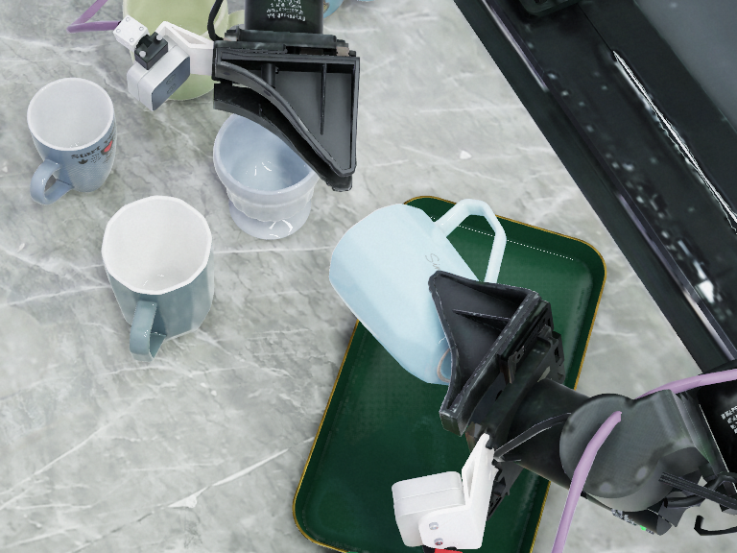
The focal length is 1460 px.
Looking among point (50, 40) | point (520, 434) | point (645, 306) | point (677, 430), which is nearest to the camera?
point (677, 430)

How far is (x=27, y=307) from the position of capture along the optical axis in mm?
1193

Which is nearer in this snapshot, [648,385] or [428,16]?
[648,385]

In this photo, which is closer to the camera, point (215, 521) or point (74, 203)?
point (215, 521)

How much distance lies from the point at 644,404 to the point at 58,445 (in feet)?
1.72

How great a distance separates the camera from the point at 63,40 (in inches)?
51.73

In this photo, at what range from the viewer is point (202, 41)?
1.04 metres

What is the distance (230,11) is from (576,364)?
0.46 m

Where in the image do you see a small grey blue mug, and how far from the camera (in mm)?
(67,115), 1226 mm

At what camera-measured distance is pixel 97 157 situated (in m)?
1.18

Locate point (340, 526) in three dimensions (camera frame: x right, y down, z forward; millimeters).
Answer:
(-22, 191, 1118)

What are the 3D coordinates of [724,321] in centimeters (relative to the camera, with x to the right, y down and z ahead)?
(29.5, 3.7, 121.3)

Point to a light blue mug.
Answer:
(368, 278)

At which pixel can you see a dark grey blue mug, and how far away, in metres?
[147,238], 1.160 metres

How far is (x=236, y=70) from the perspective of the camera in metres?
1.00

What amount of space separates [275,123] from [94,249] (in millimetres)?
244

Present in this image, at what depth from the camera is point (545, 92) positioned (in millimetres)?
1327

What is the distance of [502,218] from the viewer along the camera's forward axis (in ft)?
4.01

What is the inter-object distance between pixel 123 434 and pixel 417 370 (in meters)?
0.30

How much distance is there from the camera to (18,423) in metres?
1.15
